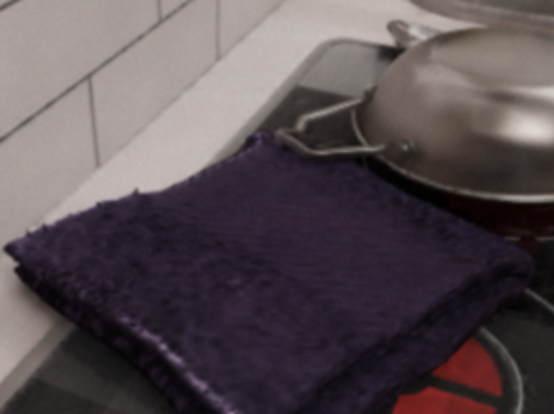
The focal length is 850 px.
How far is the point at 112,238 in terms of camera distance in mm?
241

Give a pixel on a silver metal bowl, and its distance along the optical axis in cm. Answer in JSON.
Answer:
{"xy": [515, 80], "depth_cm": 27.1}

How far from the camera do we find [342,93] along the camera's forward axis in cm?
35.0

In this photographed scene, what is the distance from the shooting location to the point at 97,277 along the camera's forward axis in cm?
22.7

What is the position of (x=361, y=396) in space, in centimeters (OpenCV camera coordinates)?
(2.0, 4.6, 20.6)

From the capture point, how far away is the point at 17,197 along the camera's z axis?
0.869 feet

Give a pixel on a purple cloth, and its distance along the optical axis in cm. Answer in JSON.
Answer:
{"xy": [238, 344], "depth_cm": 20.8}

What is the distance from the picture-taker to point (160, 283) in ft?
0.74

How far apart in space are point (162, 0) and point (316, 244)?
130 millimetres

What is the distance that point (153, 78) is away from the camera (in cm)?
33.0

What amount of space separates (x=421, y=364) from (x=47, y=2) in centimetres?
15.1

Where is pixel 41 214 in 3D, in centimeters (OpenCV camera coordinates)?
(-7.8, 0.2, 28.0)

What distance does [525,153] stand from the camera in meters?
0.26

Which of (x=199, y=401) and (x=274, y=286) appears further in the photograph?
(x=274, y=286)

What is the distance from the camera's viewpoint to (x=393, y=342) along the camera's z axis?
218 mm

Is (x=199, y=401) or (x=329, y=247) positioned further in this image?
(x=329, y=247)

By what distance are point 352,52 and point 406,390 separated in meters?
0.20

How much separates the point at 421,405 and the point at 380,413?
0.01 meters
